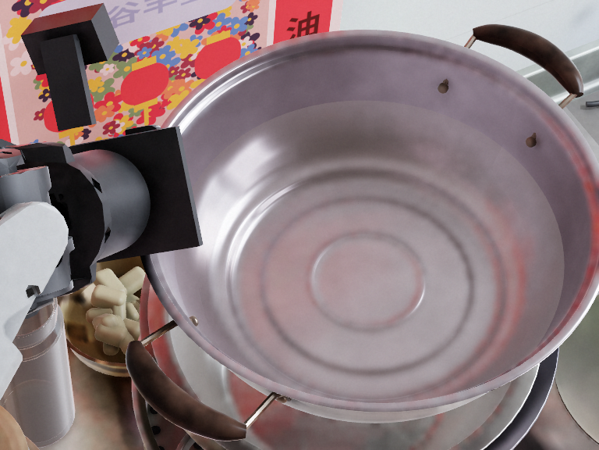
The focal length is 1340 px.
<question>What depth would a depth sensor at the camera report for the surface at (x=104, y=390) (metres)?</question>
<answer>Somewhere near 1.112m.</answer>
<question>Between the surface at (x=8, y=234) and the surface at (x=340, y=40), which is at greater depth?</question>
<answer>The surface at (x=340, y=40) is more distant.</answer>
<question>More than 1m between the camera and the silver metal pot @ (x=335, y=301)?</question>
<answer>no</answer>
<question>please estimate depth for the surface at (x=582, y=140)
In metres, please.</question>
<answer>I'd estimate 0.813m.</answer>
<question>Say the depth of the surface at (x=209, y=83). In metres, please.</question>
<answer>Its depth is about 0.839m.</answer>
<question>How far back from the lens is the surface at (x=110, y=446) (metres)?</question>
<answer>1.082m.</answer>
